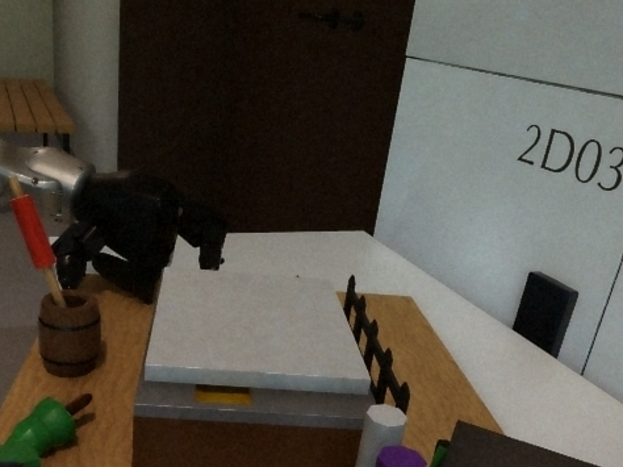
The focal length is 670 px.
what length is the barrel
A) 6.2 centimeters
B) 11.1 centimeters
Answer: A)
Tell me the distance between the light grey slab at pixel [216, 316] and the barrel at pixel [69, 344].
A) 25.0 centimeters
B) 16.9 centimeters
C) 11.5 centimeters
Answer: C)
8 centimeters of clearance, enough for the barrel?
A) No
B) Yes
Answer: B)
What's the depth to the barrel?
A) 80.2 centimeters
B) 45.4 centimeters
Answer: B)
